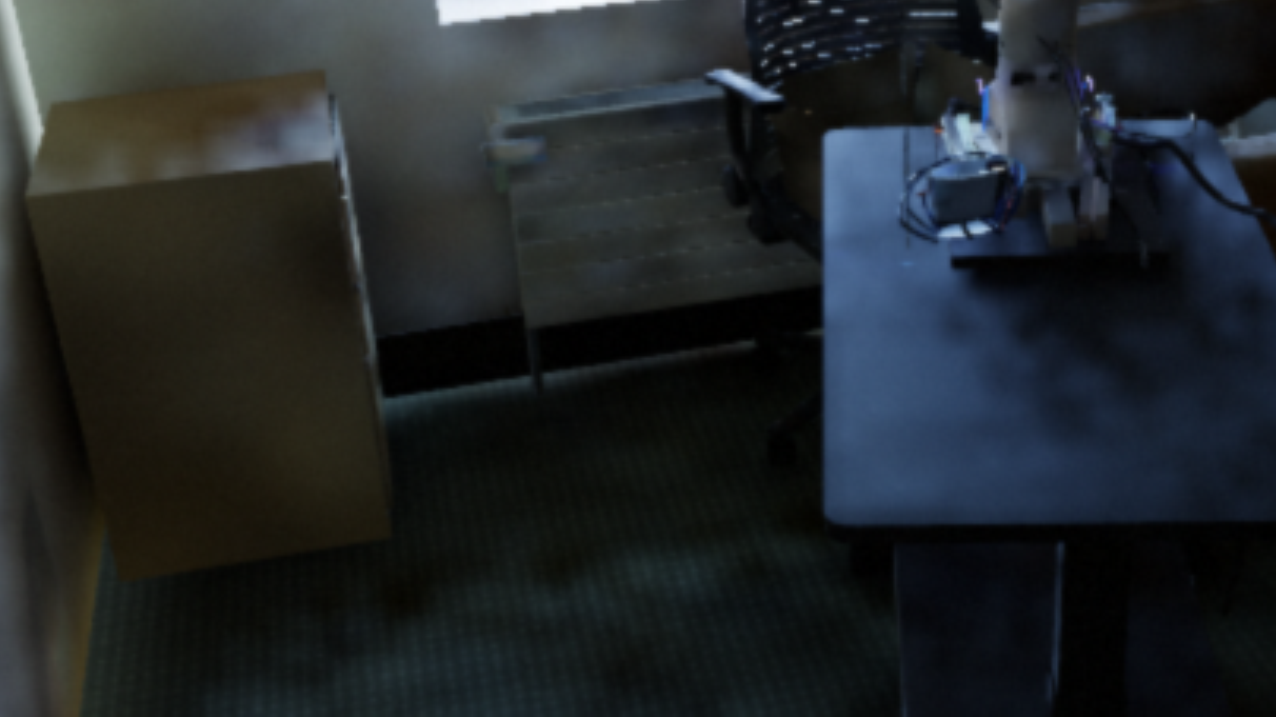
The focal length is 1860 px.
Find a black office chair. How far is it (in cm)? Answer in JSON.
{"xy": [769, 216], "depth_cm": 339.1}
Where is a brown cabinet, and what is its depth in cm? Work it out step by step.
Location: (225, 456)
Edges: (171, 88), (247, 562)
Apparent size = sqrt((247 - 171)^2 + (562 - 88)^2) = 480 px
Physical size ≈ 84.2 cm
Depth = focal length * physical size / apparent size = 1860 * 84.2 / 480 = 326.3 cm
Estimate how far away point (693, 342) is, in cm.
387.3
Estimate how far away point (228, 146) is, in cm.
307.1
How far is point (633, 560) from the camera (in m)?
3.244
